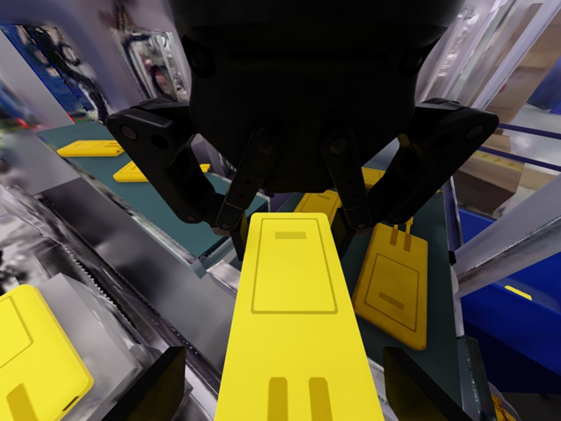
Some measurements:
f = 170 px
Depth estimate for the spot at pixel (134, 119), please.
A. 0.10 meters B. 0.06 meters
B.
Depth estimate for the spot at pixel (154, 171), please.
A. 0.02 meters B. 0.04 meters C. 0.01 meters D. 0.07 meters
D.
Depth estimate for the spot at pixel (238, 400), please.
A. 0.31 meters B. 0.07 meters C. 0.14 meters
B.
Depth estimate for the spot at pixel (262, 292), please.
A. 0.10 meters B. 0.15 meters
A.
